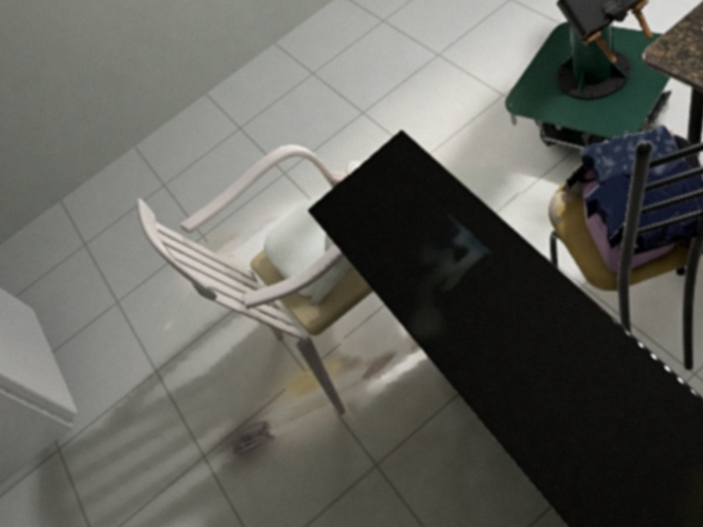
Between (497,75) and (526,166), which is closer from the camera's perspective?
(526,166)

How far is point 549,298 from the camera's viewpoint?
1165 mm

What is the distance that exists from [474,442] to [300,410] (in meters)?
0.62

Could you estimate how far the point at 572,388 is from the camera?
3.489 feet

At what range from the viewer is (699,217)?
1342 mm

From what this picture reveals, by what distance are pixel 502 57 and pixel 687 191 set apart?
166.7 centimetres

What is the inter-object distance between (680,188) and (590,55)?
36.80 inches

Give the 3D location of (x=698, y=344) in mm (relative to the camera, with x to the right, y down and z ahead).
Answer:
(1037, 241, 1902)

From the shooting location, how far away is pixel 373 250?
1374 mm

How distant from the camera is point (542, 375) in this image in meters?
1.09

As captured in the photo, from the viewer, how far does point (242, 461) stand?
2234mm

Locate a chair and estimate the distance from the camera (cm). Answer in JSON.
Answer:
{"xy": [583, 250], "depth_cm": 164.3}

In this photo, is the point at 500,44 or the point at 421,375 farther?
the point at 500,44

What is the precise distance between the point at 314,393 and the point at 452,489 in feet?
1.95

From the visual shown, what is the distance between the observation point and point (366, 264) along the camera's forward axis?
1.36 m

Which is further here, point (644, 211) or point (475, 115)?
point (475, 115)

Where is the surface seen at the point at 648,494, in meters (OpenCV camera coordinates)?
(0.438, 0.341, 0.937)

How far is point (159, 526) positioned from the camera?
2.21 m
